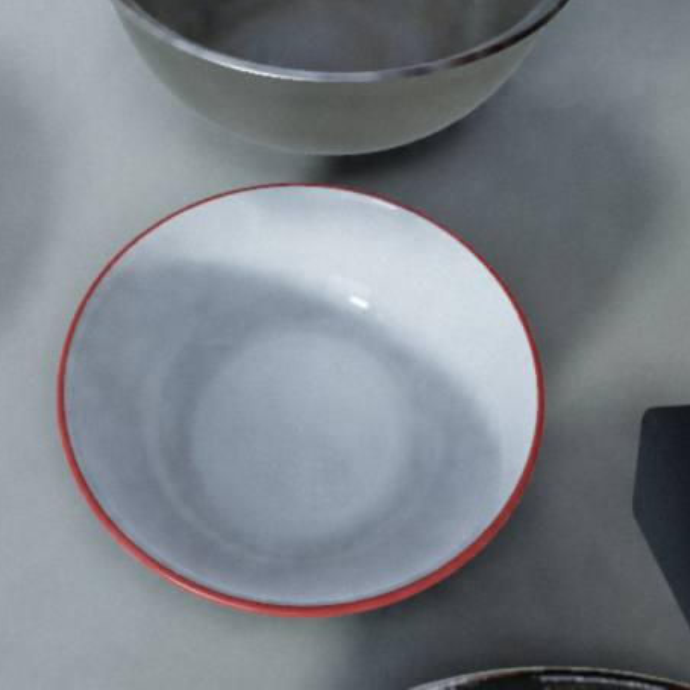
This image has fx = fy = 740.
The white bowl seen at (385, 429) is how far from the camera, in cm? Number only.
15.6
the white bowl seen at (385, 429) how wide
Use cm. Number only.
8.4
